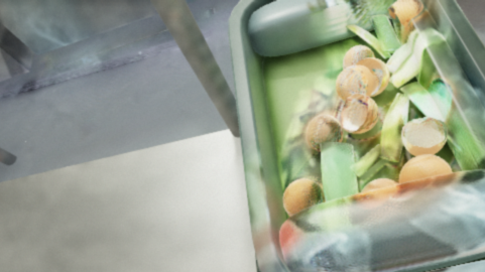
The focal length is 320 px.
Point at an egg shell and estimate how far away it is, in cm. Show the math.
Position in the image: (426, 134)
Edges: (401, 137), (447, 134)
Span in pixels = sqrt((447 - 401)**2 + (137 - 134)**2) = 46 px
Physical span ~ 4.4 cm
Depth = focal length * physical span / span in pixels = 320 * 4.4 / 46 = 30.6 cm
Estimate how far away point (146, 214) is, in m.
0.609
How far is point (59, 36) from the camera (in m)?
1.022
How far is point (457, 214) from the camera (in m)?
0.236
